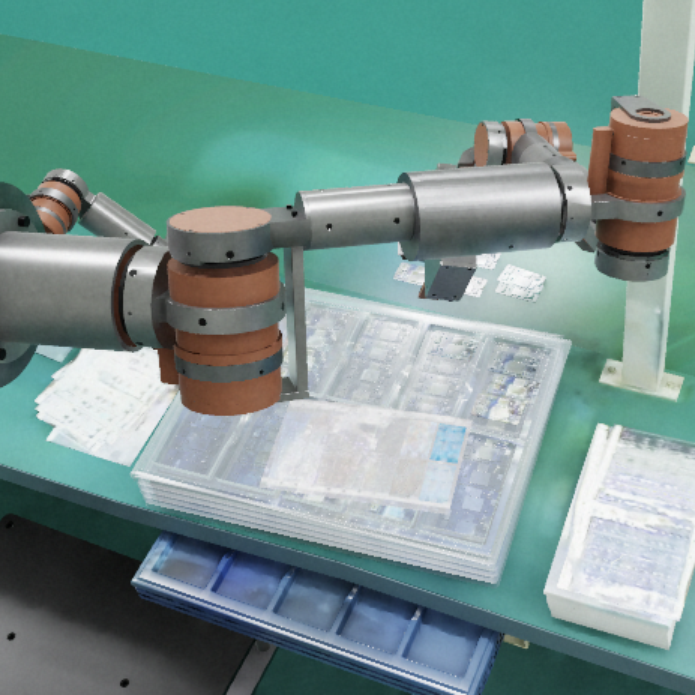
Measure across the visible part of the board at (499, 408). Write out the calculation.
Actual size ≈ 6.0 cm
Edge pixels: (474, 403), (522, 414)
Size in the image = sqrt((522 - 474)^2 + (414 - 403)^2) = 49 px
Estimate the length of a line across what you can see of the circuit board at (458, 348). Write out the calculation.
Actual size ≈ 6.1 cm
Edge pixels: (429, 343), (475, 351)
Size in the image = sqrt((475 - 429)^2 + (351 - 343)^2) = 47 px
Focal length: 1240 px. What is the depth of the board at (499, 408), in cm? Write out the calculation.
Depth = focal length * actual size / size in the image = 1240 * 6.0 / 49 = 151.8 cm
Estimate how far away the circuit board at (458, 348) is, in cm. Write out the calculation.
Depth = focal length * actual size / size in the image = 1240 * 6.1 / 47 = 160.9 cm
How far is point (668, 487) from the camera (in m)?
1.42
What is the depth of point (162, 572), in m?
1.55
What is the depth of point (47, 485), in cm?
160.0
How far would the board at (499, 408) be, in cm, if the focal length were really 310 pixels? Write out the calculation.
Depth = focal length * actual size / size in the image = 310 * 6.0 / 49 = 38.0 cm
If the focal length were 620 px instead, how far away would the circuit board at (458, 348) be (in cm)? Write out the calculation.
Depth = focal length * actual size / size in the image = 620 * 6.1 / 47 = 80.5 cm
